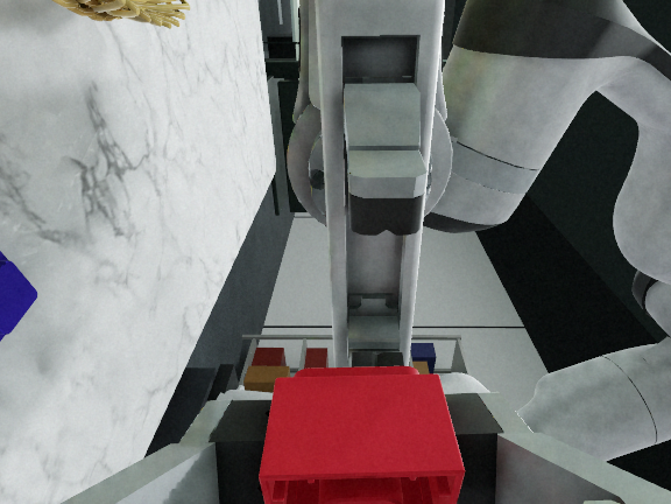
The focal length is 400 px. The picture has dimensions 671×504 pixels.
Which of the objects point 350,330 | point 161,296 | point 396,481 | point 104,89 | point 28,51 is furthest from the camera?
point 161,296

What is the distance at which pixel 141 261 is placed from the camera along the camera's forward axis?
0.356 m

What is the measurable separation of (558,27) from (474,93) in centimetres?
5.4

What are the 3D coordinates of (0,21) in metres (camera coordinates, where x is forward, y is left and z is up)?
(0.217, 0.177, 0.122)

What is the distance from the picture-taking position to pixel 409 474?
0.197 feet

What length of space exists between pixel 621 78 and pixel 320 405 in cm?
29.2

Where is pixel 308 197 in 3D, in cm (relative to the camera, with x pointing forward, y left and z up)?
(22.1, 1.5, 3.0)

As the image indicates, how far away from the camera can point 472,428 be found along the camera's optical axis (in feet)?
0.224

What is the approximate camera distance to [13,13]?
225 mm

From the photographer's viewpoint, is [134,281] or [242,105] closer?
[134,281]

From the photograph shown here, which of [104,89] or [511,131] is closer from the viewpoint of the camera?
[511,131]

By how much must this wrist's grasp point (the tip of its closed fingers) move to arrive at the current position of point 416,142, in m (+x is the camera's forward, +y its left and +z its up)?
(0.012, -0.016, 0.065)

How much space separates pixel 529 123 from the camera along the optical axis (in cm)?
24.2

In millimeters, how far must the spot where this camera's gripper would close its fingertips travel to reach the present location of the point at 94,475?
299

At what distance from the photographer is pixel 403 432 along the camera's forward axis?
66mm

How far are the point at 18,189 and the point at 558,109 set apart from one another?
319mm

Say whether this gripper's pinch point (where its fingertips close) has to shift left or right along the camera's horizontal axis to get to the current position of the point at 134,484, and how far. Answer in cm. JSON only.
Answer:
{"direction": "left", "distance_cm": 3.3}

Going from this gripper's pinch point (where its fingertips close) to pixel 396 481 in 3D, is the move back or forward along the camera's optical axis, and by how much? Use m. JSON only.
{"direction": "back", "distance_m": 0.018}

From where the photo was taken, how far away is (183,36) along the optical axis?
441 millimetres

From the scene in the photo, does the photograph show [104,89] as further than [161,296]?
No

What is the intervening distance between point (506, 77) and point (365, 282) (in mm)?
162

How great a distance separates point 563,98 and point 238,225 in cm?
50.6

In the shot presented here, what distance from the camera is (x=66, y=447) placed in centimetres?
26.6

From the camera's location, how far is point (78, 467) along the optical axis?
0.907 feet

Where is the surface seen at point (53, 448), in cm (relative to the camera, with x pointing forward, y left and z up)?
(25.4, 17.5, -12.2)

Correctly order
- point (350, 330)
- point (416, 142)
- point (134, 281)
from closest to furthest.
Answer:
point (416, 142), point (350, 330), point (134, 281)

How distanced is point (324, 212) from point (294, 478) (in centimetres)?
15.6
